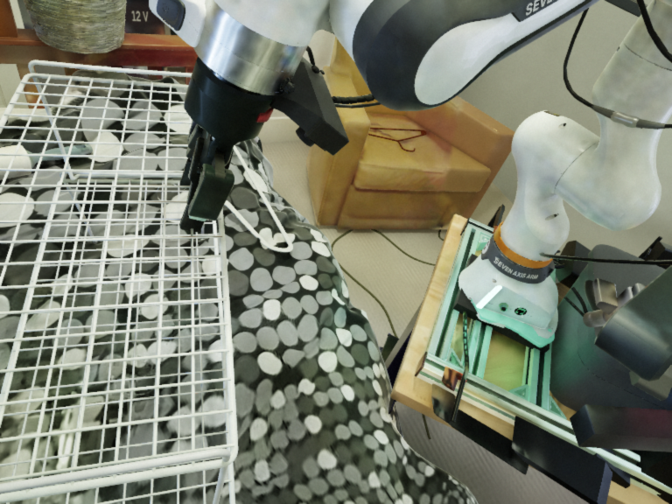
What is the depth value of the wire shelf located at (164, 458)? 313 mm.
Guess how far the white wire rack located at (97, 490) is from the lens. 466 mm.
which is nearer, the white hanger located at (251, 177) or the armchair located at (402, 167) The white hanger.
What's the distance from my viewpoint to the spot at (520, 135)? 772 mm.
How distant is the white wire rack located at (97, 490) from the spot at (410, 401)? 529 mm.
Estimate the distance from the camera to the spot at (402, 99). 339 mm.
